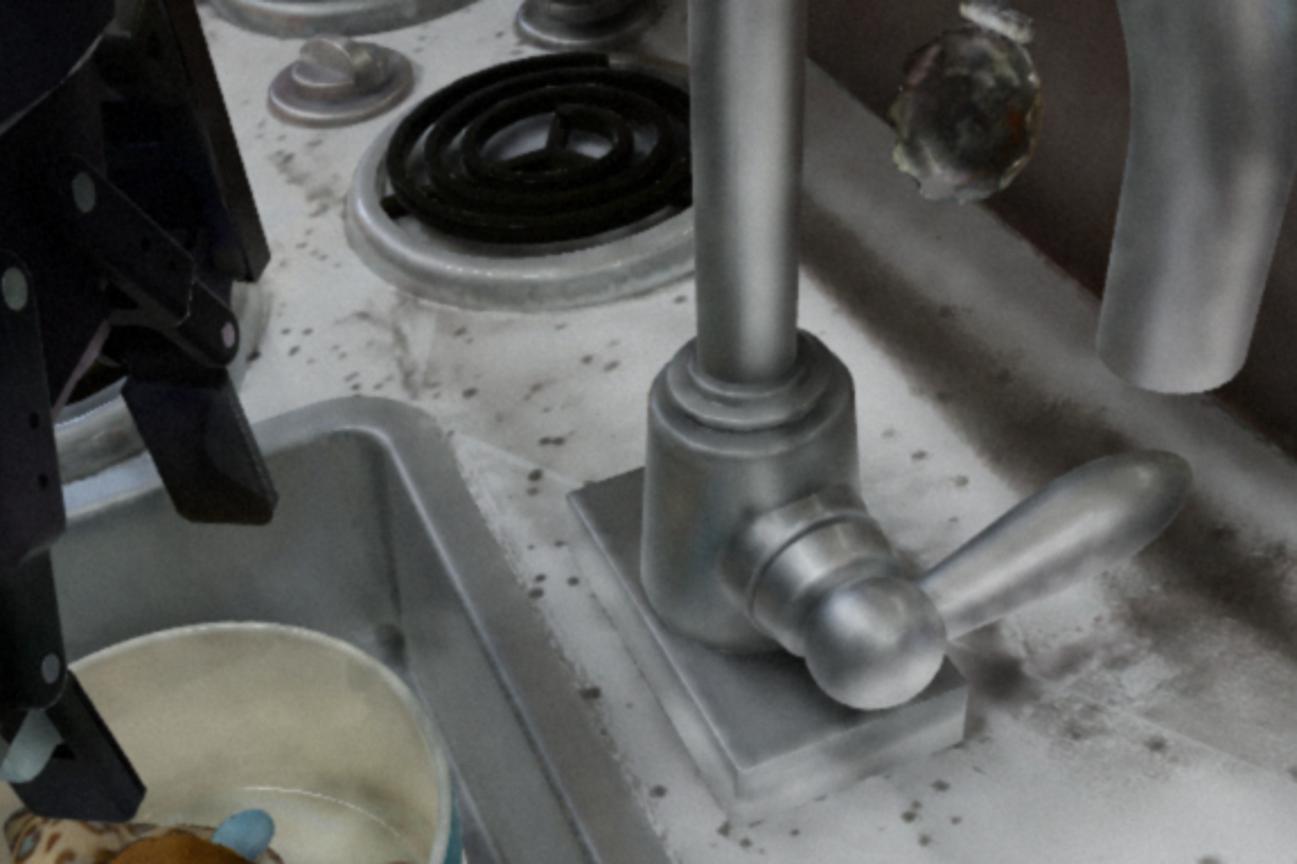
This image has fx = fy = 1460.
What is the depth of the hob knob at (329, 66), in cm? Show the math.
Physical span ≈ 3.5 cm
Opposite edges: (296, 66), (390, 66)
Span in the image = 390 - 296 = 94 px
Distance = focal length × physical span / span in the image = 1460 × 3.5 / 94 = 54.4 cm
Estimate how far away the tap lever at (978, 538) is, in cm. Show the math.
Physical span ≈ 6.7 cm
Opposite edges: (796, 656), (1108, 455)
Span in the image = √((1108 - 796)² + (656 - 455)²) = 371 px
Distance = focal length × physical span / span in the image = 1460 × 6.7 / 371 = 26.4 cm
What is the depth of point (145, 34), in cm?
24.2
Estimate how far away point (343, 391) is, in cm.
40.2
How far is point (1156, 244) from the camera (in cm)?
17.0
